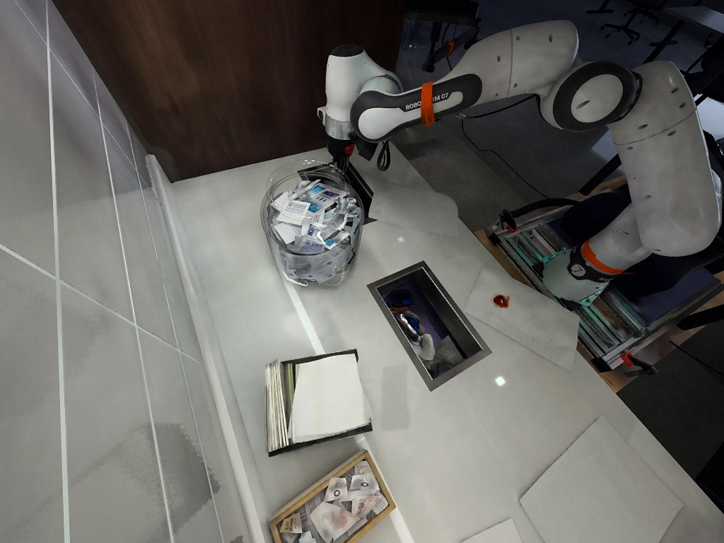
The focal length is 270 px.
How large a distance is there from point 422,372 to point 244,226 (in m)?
0.603

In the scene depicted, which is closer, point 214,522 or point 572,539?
point 214,522

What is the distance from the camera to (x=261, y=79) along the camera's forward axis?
0.710 m

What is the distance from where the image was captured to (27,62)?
303mm

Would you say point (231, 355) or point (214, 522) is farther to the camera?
point (231, 355)

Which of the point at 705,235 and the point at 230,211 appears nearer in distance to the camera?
the point at 705,235

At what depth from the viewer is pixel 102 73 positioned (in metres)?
0.566

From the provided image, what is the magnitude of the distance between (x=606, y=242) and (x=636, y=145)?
24.8 centimetres

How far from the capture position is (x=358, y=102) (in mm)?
544

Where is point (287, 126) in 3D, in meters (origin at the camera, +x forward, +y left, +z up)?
(0.846, 0.232, 0.451)

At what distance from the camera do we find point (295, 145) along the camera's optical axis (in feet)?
2.983

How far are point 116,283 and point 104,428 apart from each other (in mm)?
164

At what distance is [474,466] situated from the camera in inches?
20.85

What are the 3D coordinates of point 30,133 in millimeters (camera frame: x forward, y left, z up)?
(256, 313, 130)

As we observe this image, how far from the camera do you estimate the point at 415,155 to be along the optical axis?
240.6 centimetres

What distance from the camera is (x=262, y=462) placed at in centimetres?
49.7

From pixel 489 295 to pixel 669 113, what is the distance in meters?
0.466
